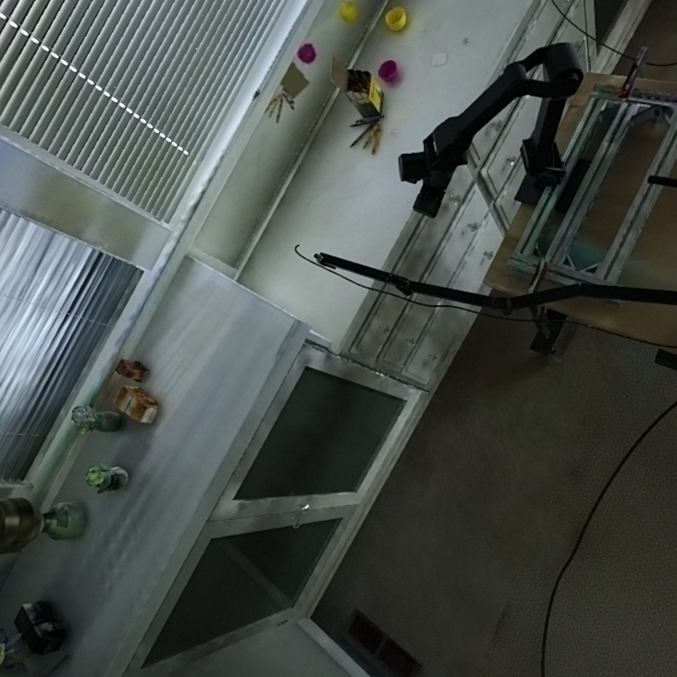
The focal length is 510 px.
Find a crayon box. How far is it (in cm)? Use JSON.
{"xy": [371, 108], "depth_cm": 147.4}
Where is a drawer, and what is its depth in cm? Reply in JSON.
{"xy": [446, 267], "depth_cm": 172.4}
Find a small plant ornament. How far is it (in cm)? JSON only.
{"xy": [101, 477], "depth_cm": 127.2}
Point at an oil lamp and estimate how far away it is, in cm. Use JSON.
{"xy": [6, 518], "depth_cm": 118.2}
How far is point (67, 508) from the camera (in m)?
1.34
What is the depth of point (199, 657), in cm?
160.0
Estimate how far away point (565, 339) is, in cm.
198.2
